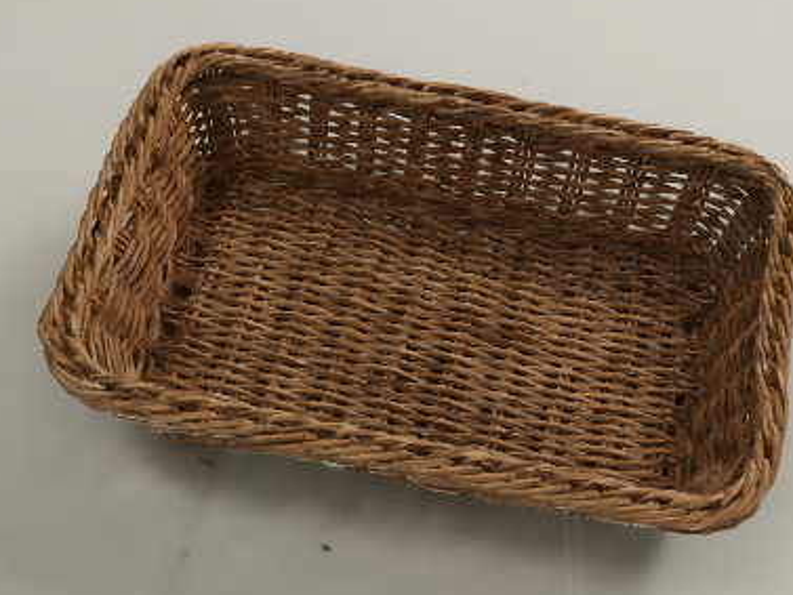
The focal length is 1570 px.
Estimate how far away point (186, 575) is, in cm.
63.1
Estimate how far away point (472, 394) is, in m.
0.683
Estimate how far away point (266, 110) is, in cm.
71.8
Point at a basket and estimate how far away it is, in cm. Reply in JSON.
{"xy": [712, 436], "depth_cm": 66.2}
